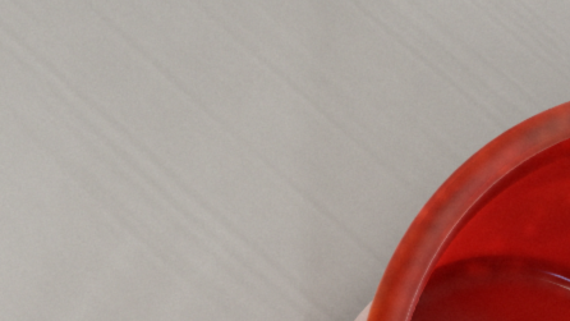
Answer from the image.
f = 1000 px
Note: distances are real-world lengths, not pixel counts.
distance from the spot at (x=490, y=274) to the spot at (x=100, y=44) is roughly 9.3 cm
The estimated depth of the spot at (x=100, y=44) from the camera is 21.0 cm.
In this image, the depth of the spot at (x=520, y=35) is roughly 22.2 cm.
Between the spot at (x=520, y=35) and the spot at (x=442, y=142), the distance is 3.2 cm.
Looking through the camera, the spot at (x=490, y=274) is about 20.1 cm away.
